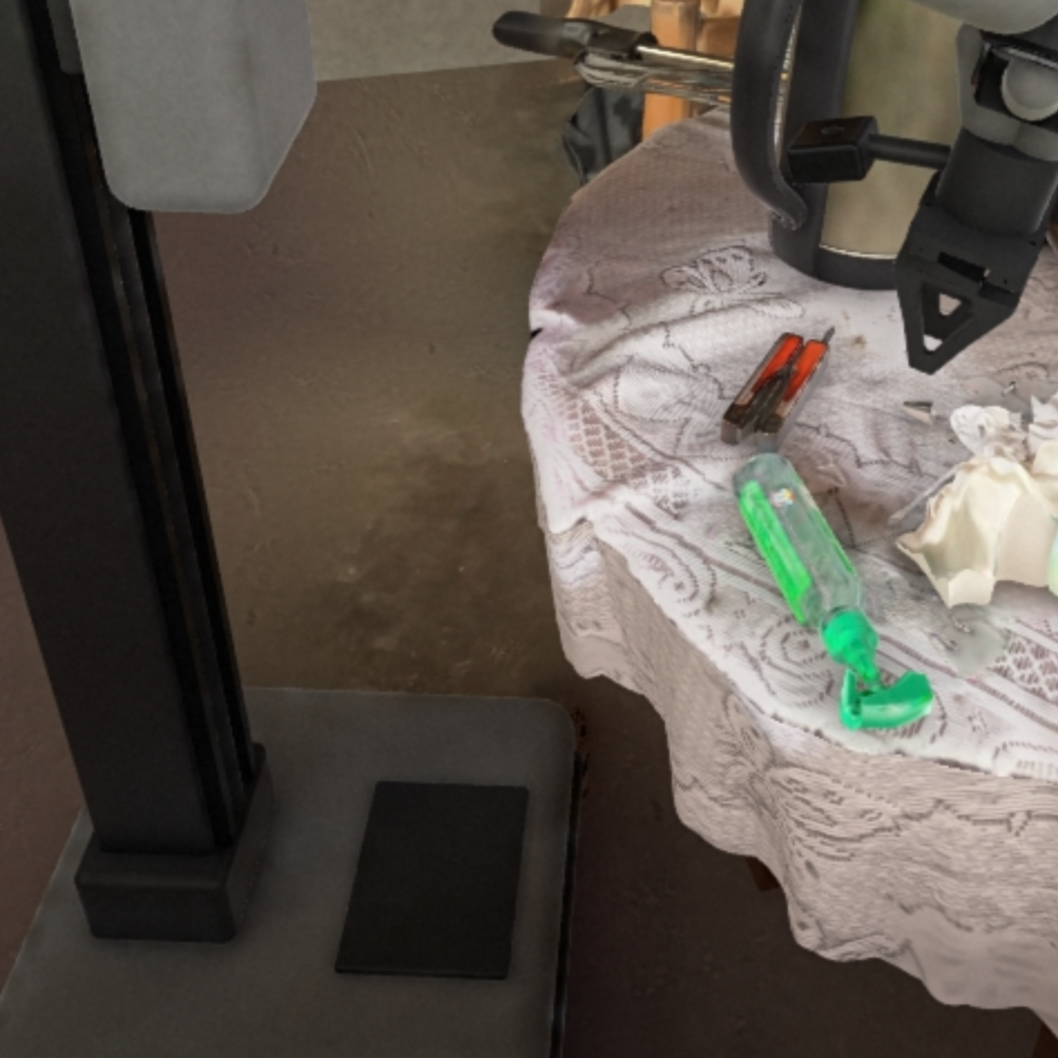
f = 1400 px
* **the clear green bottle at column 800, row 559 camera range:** 678 mm
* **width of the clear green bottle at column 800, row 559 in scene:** 35 mm
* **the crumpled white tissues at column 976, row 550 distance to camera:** 697 mm
